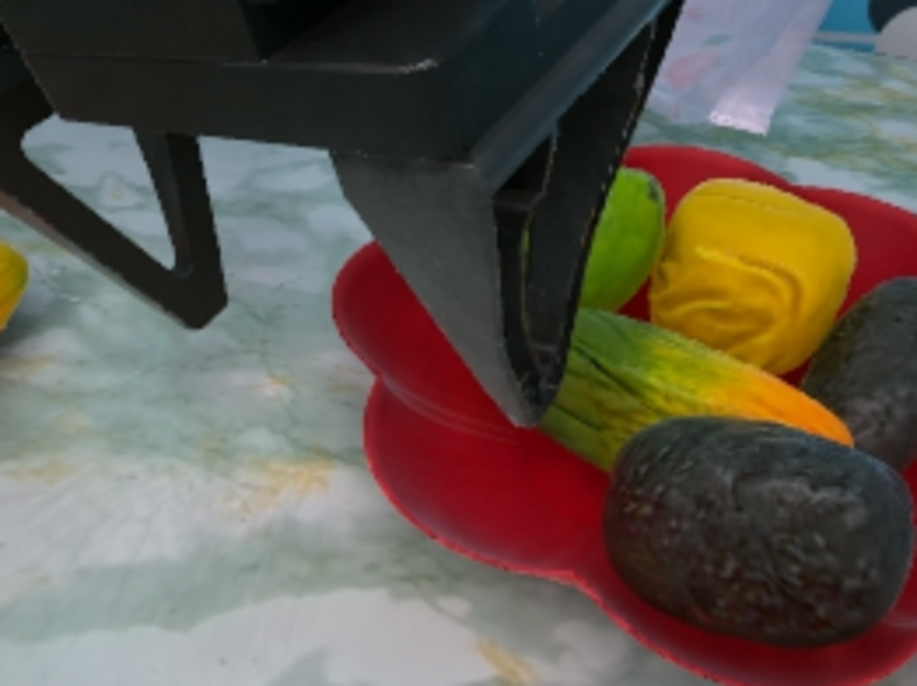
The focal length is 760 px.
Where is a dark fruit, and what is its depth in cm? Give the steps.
Position in the image: (694, 540)
Edge pixels: (737, 636), (779, 424)
Apparent span = √((779 − 737)² + (636 − 424)²) = 216 px
Actual span ≈ 5.6 cm
Depth = focal length × actual span / apparent span = 760 × 5.6 / 216 = 19.7 cm
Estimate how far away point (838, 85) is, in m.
0.533
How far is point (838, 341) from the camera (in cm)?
26.1
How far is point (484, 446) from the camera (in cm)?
26.4
